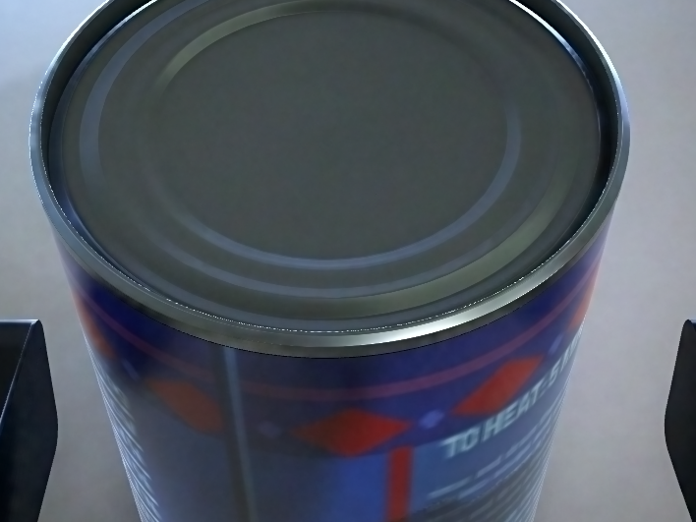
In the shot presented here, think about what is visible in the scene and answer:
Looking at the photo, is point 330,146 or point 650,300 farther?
point 650,300

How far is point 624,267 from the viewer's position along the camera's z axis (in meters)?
0.273

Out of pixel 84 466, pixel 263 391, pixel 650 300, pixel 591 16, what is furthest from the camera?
pixel 591 16

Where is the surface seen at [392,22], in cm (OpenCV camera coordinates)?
(0.6, -3.3, 15.8)

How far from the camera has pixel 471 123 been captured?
0.479 feet

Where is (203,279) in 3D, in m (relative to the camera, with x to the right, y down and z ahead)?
(-0.016, 0.002, 0.128)

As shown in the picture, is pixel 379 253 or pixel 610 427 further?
pixel 610 427

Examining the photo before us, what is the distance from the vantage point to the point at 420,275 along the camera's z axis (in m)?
0.129

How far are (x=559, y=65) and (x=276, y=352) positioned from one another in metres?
0.058

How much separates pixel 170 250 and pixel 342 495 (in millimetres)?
39

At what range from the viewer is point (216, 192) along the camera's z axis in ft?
0.455

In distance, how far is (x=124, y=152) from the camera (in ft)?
0.464

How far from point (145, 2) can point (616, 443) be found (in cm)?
13.9

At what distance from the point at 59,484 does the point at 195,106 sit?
11.8 centimetres

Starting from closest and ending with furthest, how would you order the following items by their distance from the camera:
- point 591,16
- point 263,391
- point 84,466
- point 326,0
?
1. point 263,391
2. point 326,0
3. point 84,466
4. point 591,16

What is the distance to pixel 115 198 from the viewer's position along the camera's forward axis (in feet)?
0.447

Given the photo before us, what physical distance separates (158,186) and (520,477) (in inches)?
2.66

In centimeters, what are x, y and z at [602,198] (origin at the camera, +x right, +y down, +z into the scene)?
(2.9, -0.7, 13.2)

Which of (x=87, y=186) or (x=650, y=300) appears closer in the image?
(x=87, y=186)

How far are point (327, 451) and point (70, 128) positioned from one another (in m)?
0.051

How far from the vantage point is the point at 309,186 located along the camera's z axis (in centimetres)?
13.9

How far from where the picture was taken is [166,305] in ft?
0.402

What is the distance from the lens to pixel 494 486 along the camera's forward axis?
6.26 inches
